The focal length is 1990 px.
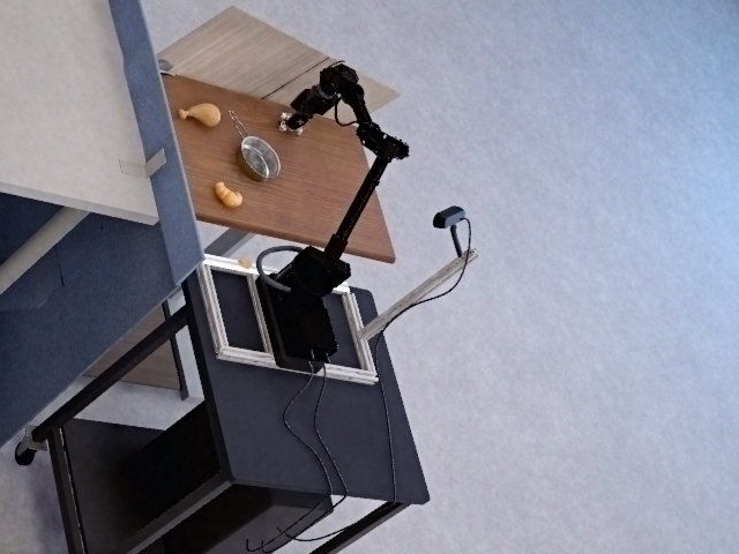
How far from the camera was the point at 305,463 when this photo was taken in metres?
3.780

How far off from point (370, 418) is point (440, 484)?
1.157 metres

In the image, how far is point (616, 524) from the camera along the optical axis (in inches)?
217.29

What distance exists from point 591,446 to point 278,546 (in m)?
1.874

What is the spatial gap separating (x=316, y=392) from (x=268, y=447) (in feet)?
0.708

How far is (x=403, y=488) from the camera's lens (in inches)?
154.92

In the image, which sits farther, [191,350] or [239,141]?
[191,350]

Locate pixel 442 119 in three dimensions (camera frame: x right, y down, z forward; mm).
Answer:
(221, -476, 6004)

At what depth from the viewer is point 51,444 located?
13.425 ft

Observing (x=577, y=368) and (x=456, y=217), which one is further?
(x=577, y=368)

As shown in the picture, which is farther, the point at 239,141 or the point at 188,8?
the point at 188,8

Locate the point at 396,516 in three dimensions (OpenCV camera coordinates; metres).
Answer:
(0.067, 0.592, 4.913)

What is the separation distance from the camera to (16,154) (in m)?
3.573

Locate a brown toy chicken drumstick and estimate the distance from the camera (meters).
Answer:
(213, 117), 3.988 meters

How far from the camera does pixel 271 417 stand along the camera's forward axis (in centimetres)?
378.4

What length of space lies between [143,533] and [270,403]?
0.350 metres

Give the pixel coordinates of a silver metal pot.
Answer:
[265, 161]

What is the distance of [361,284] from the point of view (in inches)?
208.97

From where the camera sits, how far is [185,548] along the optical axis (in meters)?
4.063
